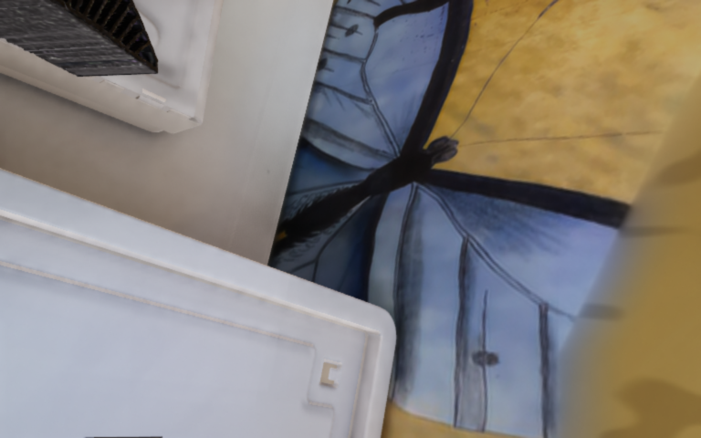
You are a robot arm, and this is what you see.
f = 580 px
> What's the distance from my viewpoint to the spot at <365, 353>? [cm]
51.1
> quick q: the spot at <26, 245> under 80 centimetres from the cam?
yes
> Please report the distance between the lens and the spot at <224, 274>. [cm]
39.3
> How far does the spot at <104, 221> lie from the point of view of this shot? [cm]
33.6
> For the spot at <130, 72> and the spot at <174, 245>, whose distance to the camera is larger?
spot at <174, 245>
